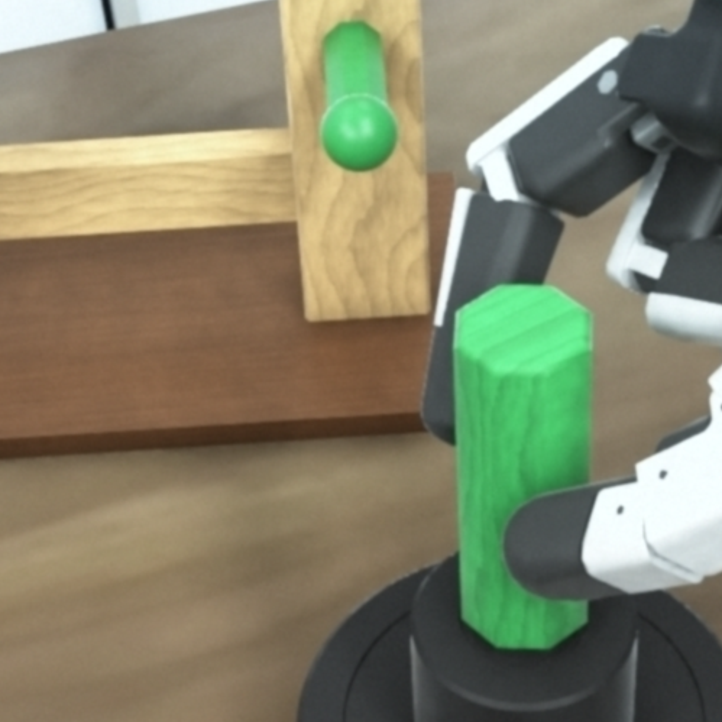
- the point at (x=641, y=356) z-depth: 0.643m
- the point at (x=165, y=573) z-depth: 0.599m
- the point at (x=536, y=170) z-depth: 0.466m
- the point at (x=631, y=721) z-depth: 0.505m
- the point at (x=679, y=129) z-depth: 0.447m
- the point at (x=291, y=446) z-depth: 0.626m
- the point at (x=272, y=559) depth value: 0.600m
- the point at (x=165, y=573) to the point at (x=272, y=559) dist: 0.026m
